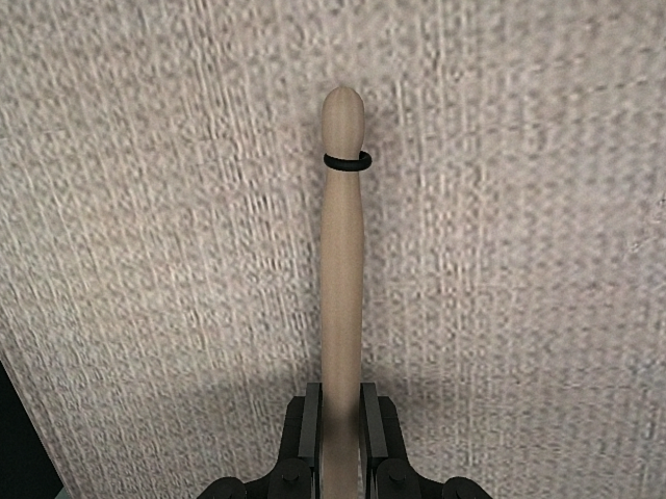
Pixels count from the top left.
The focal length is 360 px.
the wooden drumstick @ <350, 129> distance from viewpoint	105 mm
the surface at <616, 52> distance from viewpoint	129 mm
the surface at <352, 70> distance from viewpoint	130 mm
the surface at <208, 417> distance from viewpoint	181 mm
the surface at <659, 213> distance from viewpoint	148 mm
